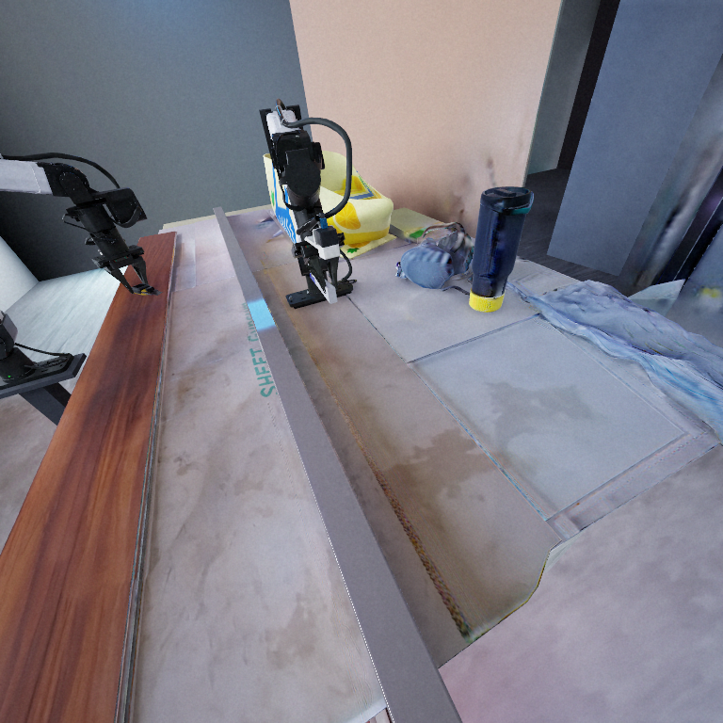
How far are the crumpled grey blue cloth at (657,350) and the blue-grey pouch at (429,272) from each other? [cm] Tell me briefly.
~53.0 centimetres
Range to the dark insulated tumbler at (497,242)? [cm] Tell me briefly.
Roughly 64.6 centimetres from the viewpoint.
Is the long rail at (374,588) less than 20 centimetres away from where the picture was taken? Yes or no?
No.
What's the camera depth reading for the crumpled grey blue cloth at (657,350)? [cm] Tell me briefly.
Depth: 61.2 centimetres.
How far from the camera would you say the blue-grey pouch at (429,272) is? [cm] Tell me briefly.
Somewhere near 86.2 centimetres.
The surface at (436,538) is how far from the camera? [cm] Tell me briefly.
39.1 centimetres, roughly.
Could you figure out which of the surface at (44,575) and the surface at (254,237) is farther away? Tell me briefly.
The surface at (254,237) is further away.
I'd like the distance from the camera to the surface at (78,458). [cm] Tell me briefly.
That's 52.6 centimetres.
